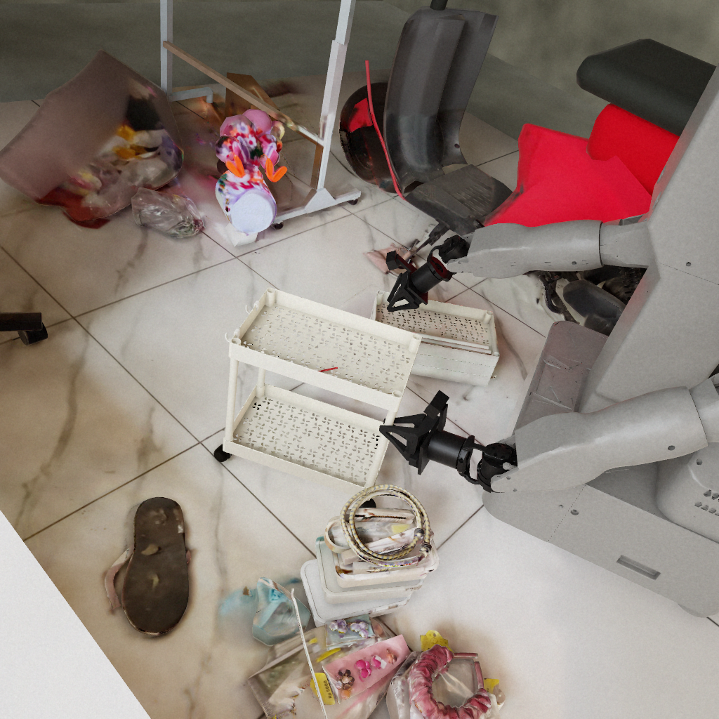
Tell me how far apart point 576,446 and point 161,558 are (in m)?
0.740

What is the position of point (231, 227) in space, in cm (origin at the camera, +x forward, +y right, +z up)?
(197.9, -38.6, 39.9)

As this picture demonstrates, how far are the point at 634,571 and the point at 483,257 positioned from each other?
0.701m

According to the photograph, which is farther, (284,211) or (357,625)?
(284,211)

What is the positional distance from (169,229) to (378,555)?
4.162 ft

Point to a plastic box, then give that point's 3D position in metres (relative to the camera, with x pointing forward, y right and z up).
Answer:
[326, 567], at (1.122, -0.056, -0.356)

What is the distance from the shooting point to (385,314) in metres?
1.735

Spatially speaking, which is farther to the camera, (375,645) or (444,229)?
(444,229)

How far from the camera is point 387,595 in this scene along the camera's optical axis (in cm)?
113.9

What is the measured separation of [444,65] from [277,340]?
1.145 m

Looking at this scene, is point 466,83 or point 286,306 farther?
point 466,83

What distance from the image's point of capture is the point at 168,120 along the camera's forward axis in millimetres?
2304

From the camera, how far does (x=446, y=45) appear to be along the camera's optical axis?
186.9 centimetres

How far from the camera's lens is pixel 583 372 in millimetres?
1438

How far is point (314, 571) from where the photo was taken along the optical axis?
3.841 ft

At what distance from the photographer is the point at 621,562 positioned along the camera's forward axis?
126.7cm

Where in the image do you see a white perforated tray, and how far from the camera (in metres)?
(309,375), 1.154 metres

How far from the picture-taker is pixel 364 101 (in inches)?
83.06

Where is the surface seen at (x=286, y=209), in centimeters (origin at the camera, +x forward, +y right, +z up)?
(210.9, -23.6, 48.2)

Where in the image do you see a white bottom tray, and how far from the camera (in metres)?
[247,451], 1.329 metres
